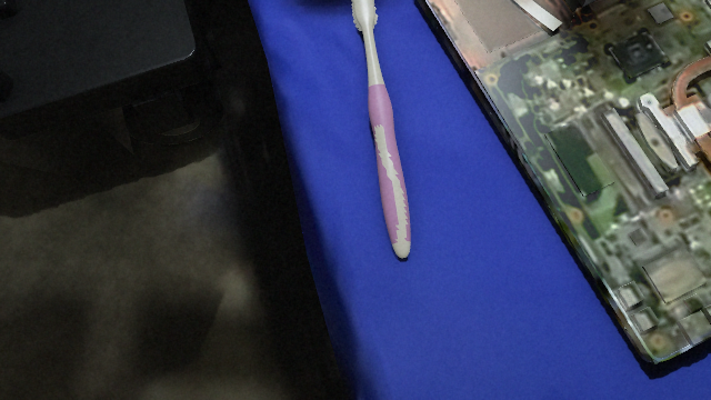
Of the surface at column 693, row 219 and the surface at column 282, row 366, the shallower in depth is the surface at column 693, row 219.
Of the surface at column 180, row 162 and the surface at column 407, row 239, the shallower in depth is the surface at column 407, row 239.
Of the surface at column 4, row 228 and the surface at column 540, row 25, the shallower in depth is the surface at column 540, row 25.
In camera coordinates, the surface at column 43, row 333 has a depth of 1118 mm.
